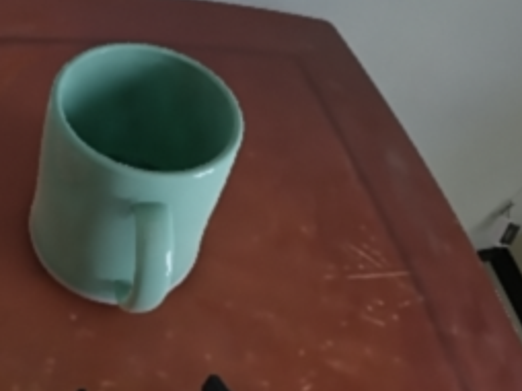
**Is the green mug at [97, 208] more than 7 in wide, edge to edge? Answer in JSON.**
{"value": false}

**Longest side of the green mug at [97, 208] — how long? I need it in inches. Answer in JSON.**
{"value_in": 5.1}

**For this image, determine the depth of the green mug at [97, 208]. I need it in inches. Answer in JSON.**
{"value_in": 7.4}

